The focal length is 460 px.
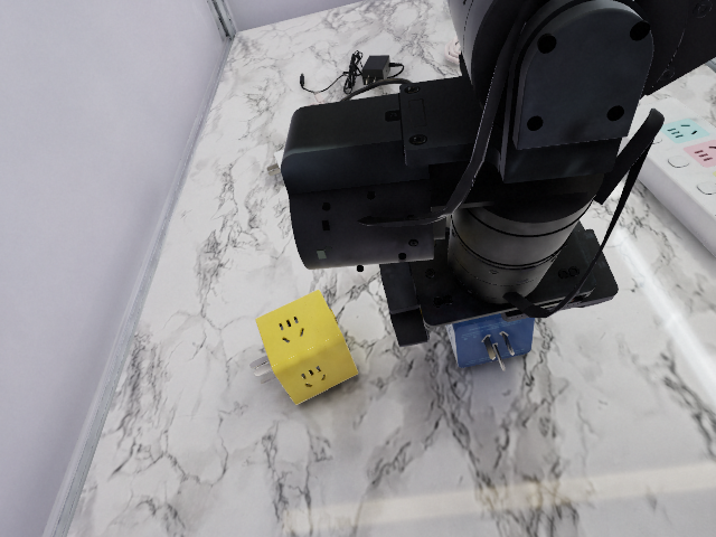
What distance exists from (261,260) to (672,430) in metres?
0.399

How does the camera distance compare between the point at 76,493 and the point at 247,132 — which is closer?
the point at 76,493

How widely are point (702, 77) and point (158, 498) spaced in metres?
0.738

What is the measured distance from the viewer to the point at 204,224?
583 mm

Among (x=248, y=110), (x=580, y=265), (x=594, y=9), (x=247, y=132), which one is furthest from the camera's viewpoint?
(x=248, y=110)

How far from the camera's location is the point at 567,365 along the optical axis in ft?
1.185

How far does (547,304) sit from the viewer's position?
0.900 feet

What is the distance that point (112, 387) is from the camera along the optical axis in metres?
0.462

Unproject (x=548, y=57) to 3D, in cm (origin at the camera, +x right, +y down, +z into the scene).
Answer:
(4.9, -5.4, 11.8)

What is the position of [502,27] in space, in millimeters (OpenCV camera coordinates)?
(39, -66, 126)

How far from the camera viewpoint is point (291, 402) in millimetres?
391

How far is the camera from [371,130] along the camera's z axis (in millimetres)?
177

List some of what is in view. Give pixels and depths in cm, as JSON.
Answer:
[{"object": "black power adapter", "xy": [370, 69], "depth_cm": 70.8}, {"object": "yellow plug adapter", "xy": [305, 358], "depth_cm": 34.8}]

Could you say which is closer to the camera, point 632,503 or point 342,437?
point 632,503

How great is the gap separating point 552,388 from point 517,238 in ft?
0.686

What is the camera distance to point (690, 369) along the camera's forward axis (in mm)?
339

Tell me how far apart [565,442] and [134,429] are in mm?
352

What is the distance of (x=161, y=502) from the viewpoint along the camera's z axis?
0.357 meters
